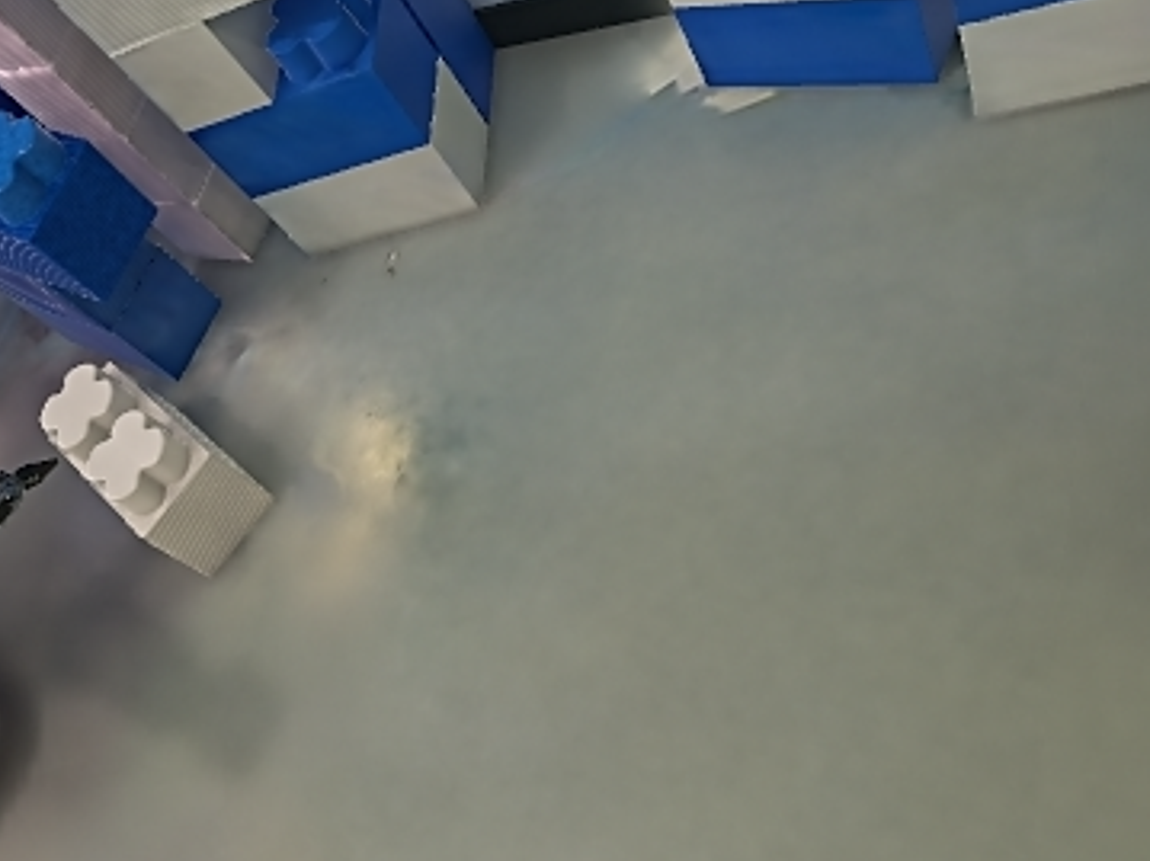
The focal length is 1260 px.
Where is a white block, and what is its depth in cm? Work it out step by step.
Pixel: (100, 443)
Edges: (64, 385), (237, 544)
Size in pixels = sqrt((237 - 64)^2 + (544 - 385)^2) = 235 px
Real size ≈ 33.7 cm
Distance = focal length * real size / size in pixels = 1260 * 33.7 / 235 = 180.7 cm
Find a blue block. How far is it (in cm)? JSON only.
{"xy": [72, 225], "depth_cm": 159.8}
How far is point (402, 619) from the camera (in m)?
1.639
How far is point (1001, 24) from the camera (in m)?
1.339
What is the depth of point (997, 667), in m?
1.255
